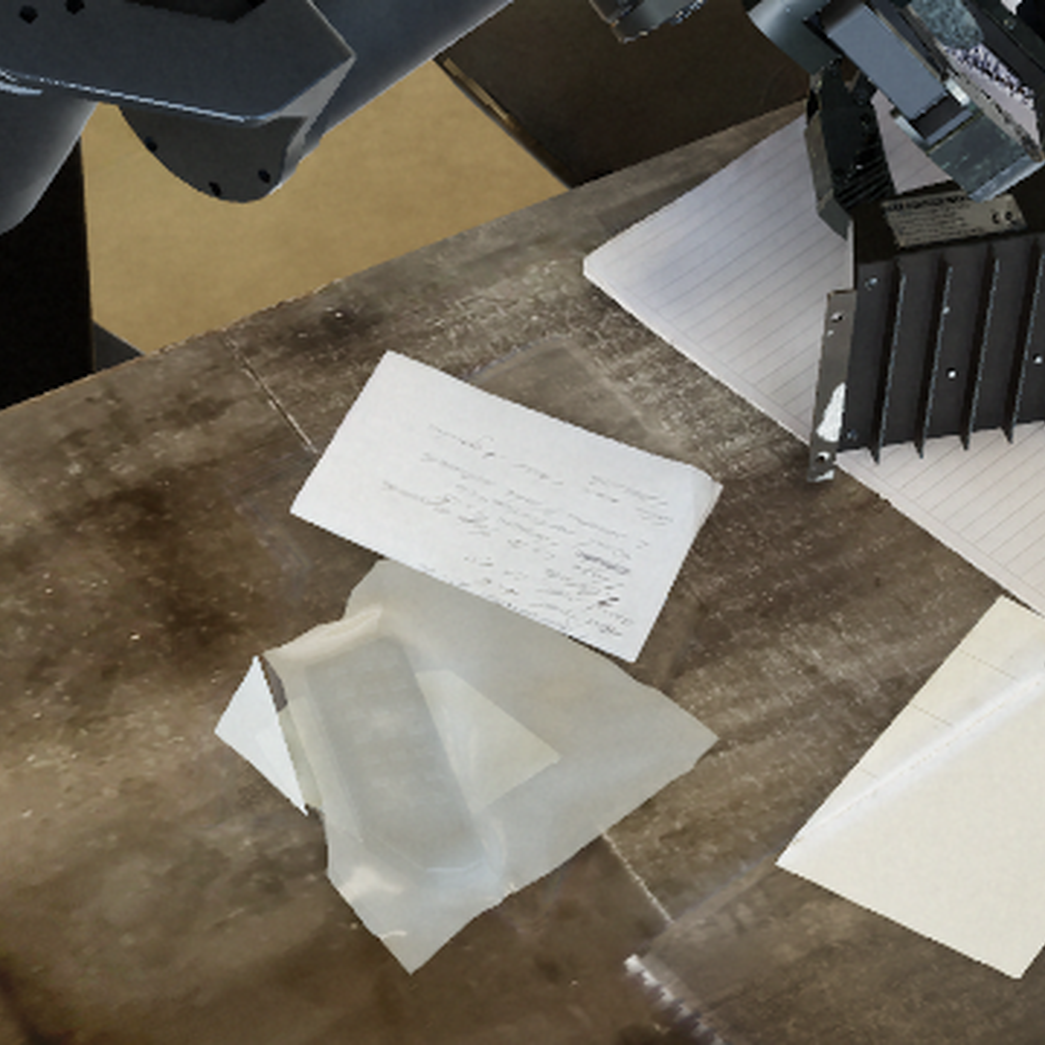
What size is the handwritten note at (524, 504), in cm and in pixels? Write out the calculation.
Physical span ≈ 14.6 cm
Opposite edges: (342, 426), (678, 571)
Span in pixels = √((678 − 342)² + (571 − 426)²) = 366 px
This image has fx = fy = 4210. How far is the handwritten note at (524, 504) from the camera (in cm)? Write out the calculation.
Depth = focal length × physical span / span in pixels = 4210 × 14.6 / 366 = 167.9 cm
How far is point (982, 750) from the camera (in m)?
1.603
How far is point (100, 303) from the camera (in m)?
3.069
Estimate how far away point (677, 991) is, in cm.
153.1
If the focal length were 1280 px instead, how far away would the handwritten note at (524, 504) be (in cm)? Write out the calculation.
Depth = focal length × physical span / span in pixels = 1280 × 14.6 / 366 = 51.1 cm
